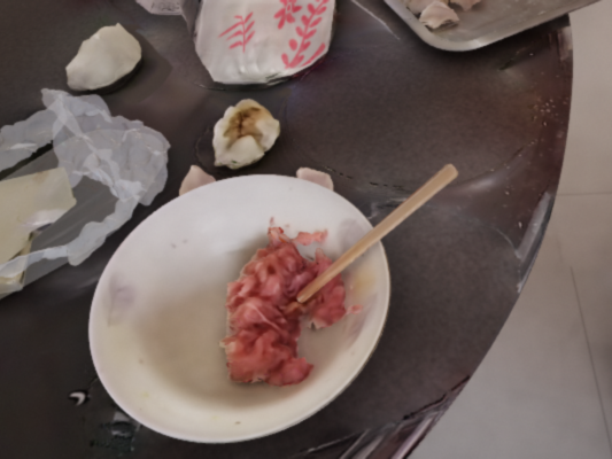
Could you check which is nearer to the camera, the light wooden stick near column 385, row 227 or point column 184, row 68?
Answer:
the light wooden stick near column 385, row 227
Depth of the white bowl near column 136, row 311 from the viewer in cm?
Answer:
37.5 cm
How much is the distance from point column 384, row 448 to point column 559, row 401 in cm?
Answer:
85.6 cm
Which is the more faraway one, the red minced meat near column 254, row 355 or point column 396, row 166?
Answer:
point column 396, row 166
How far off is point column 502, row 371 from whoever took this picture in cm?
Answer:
111.7 cm
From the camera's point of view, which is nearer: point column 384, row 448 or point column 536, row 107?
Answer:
point column 384, row 448
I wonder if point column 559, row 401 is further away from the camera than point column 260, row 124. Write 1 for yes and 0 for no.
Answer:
1
